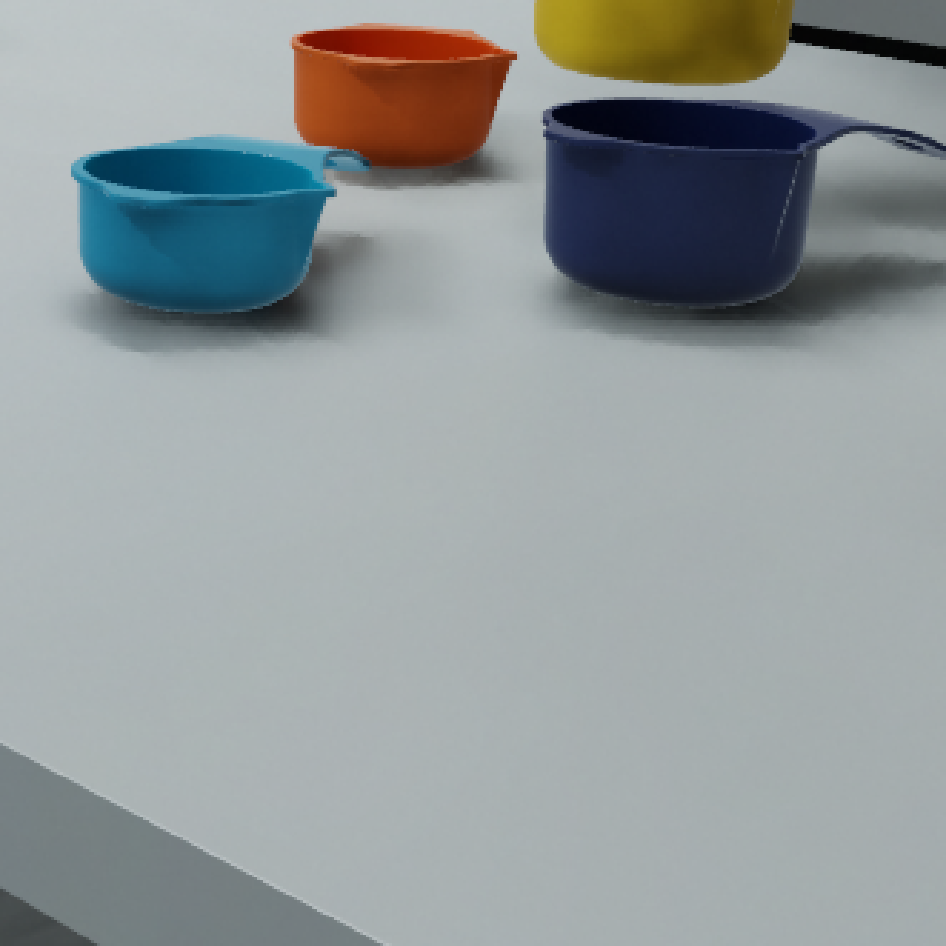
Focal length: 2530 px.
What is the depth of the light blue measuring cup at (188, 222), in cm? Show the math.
True size: about 6.1 cm
Edge pixels: (77, 222), (319, 222)
Size in the image = 319 - 77 = 242 px
Distance from the camera = focal length * true size / size in the image = 2530 * 6.1 / 242 = 63.8 cm
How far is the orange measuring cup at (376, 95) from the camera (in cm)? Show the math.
True size: about 6.8 cm
Edge pixels: (295, 95), (500, 95)
Size in the image = 500 - 295 = 205 px
Distance from the camera = focal length * true size / size in the image = 2530 * 6.8 / 205 = 83.9 cm
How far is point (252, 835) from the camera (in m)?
0.365
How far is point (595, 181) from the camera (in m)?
0.660
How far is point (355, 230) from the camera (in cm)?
74.6
